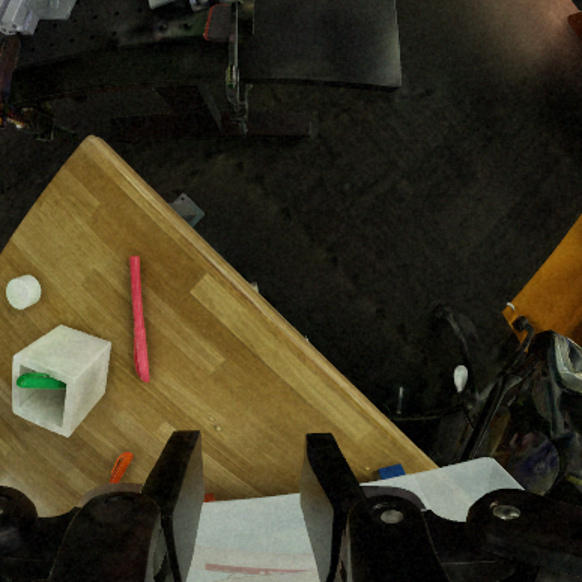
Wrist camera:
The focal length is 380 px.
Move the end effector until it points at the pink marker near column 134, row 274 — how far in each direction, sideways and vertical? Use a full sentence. The end effector points straight at the pink marker near column 134, row 274 after shifting 122 millimeters left and 58 millimeters up.
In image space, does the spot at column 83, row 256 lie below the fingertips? No.
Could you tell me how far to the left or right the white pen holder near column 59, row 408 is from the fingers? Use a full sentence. To be in line with the white pen holder near column 59, row 408, the fingertips should slide 199 millimeters left.
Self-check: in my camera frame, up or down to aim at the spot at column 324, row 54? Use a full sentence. In my own camera frame, to point at the spot at column 324, row 54 I have to go up.
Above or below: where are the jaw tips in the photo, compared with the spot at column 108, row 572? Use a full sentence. The jaw tips appear above the spot at column 108, row 572 in the photo.
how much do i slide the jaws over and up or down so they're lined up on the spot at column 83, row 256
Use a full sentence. Getting the TCP in line with the spot at column 83, row 256 takes 183 millimeters left and 77 millimeters up.
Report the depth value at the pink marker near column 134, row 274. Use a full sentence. The pink marker near column 134, row 274 is at a depth of 361 millimeters.
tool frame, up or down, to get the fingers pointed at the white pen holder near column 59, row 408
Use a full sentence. For pointing at the white pen holder near column 59, row 408, the required vertical shift in the gripper's own frame is down.
